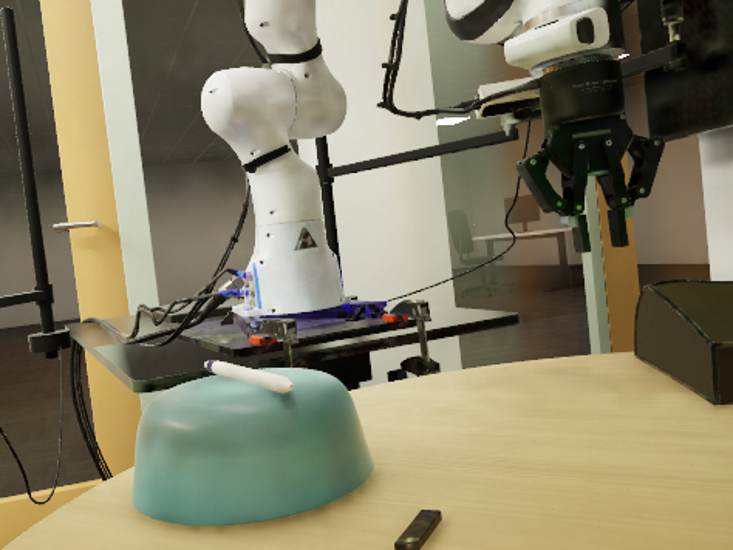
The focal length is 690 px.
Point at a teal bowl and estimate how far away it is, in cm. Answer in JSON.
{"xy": [303, 462], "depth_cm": 42.1}
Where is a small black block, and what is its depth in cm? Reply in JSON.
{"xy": [426, 522], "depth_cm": 37.0}
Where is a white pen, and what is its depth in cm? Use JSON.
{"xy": [280, 385], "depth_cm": 43.3}
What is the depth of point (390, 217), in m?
2.390
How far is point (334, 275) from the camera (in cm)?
112.1
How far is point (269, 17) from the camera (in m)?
1.033
